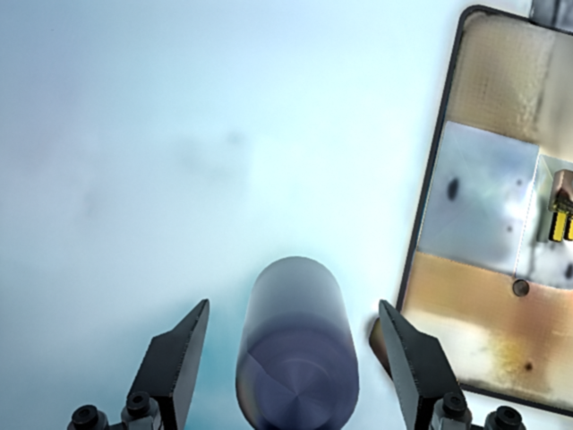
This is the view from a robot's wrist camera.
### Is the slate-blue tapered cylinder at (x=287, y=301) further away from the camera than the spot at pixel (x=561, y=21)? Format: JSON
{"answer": false}

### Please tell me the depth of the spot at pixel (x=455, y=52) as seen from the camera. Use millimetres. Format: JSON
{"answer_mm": 225}

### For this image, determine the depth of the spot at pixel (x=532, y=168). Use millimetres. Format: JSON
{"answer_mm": 221}

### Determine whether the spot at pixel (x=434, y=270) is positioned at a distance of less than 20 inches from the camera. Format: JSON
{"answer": true}

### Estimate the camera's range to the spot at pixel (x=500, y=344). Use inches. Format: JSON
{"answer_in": 8.4}

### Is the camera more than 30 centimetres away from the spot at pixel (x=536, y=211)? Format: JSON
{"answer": false}

